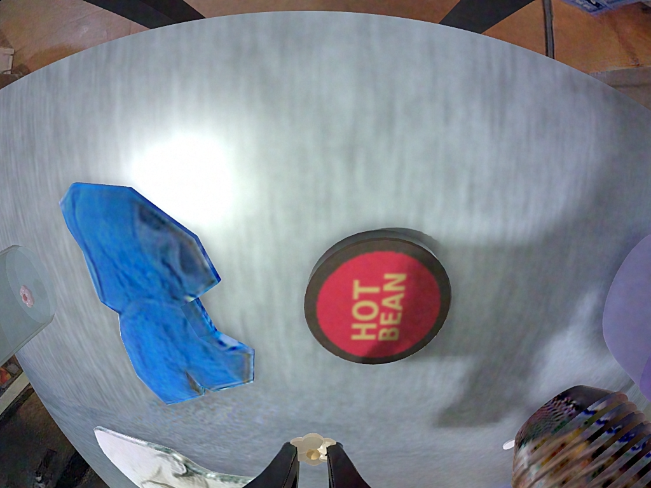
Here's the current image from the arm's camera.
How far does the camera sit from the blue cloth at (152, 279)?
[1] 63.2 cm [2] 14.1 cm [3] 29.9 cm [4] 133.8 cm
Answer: 2
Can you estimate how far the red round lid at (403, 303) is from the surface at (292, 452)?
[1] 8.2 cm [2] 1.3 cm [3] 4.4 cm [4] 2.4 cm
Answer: 1
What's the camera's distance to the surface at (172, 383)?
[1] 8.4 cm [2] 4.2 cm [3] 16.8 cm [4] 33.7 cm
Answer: 3
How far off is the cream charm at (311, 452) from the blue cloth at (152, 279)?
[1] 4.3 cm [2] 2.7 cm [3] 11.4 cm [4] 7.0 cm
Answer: 3
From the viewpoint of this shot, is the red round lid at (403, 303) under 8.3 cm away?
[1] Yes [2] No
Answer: 2
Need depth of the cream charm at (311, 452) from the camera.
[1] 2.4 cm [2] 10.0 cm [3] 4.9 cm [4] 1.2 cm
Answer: 2
